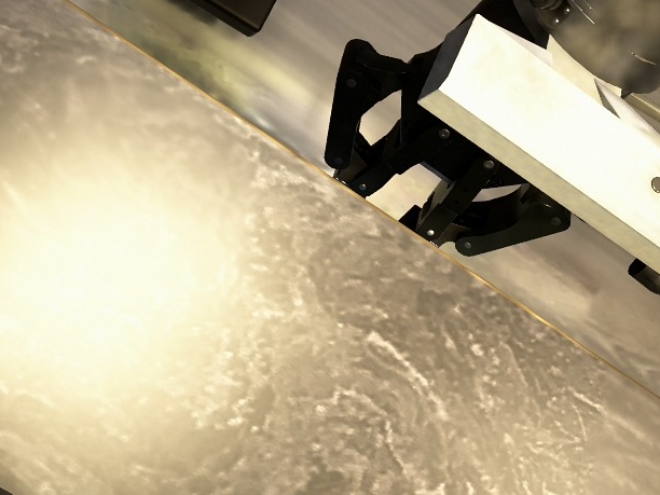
Taking depth into account, what's the distance between the point at [291, 410] and the point at [337, 57] in cm? Number only.
97.5
Taking depth into account, what's the distance between the point at [493, 399] and the point at [317, 452] in cm? Number only.
8.8
Taking depth into account, what's the distance between the point at [629, 276] and the point at [308, 99] in cm? Number only.
48.5
I want to know how far the point at [493, 399] is from the camera. Answer in cm. Number only.
56.1
